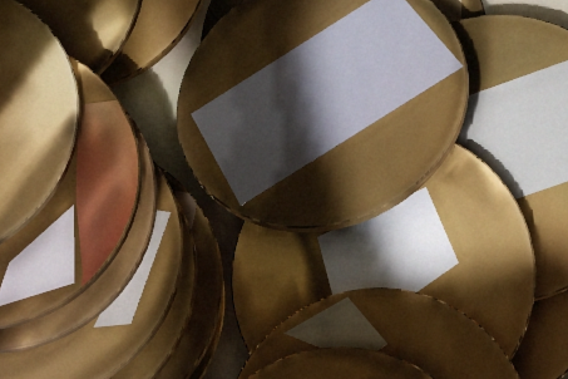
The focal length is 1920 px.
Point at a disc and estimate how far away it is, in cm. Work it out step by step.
Location: (70, 264)
Endpoints: (23, 323), (118, 97)
Apparent size = √((118 − 23)² + (323 − 97)²) = 245 px
True size ≈ 4.5 cm
Depth = focal length × true size ÷ apparent size = 1920 × 4.5 ÷ 245 = 35.3 cm
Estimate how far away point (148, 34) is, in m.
0.374
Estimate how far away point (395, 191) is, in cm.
34.5
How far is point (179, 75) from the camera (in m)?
0.374
